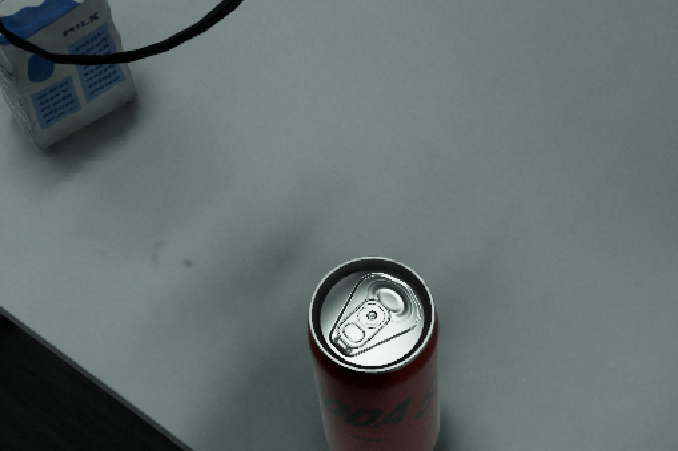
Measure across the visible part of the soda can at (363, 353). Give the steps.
True size ≈ 5.5 cm
Edge pixels: (310, 353), (439, 353)
Size in pixels = 439 − 310 = 129 px
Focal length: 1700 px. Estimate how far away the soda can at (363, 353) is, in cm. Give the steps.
Depth = focal length × true size ÷ size in pixels = 1700 × 5.5 ÷ 129 = 72.5 cm
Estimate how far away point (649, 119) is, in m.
0.920
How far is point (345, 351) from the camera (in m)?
0.713
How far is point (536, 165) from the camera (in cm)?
91.0
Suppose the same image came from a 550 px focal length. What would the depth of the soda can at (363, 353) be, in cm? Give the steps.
Depth = focal length × true size ÷ size in pixels = 550 × 5.5 ÷ 129 = 23.4 cm
